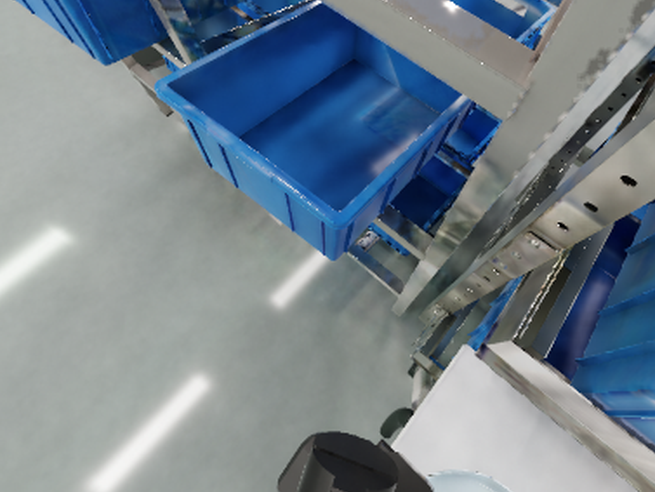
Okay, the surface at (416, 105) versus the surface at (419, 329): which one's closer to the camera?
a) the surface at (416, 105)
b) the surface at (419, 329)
a)
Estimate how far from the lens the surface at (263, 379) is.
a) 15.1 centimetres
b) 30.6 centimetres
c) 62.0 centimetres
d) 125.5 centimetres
d)
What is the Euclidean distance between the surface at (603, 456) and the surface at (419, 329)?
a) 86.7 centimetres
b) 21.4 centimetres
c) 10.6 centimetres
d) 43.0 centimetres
a)
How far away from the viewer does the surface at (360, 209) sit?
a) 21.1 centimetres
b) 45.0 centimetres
b)
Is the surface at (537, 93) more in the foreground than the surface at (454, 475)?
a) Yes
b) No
a)
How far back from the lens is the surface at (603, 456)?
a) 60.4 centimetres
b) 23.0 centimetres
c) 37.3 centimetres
c)
